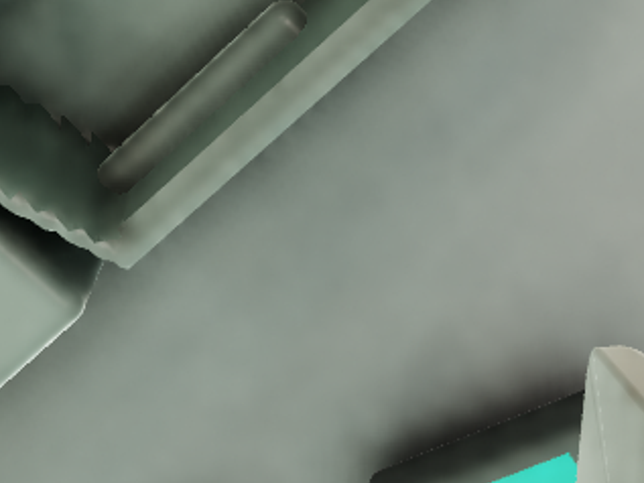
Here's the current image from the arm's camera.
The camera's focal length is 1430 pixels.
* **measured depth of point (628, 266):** 19 cm
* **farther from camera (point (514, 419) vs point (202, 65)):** Point (514, 419)
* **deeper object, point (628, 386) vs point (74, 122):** Point (74, 122)
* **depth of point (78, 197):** 17 cm
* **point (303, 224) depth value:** 19 cm
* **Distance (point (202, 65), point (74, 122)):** 2 cm
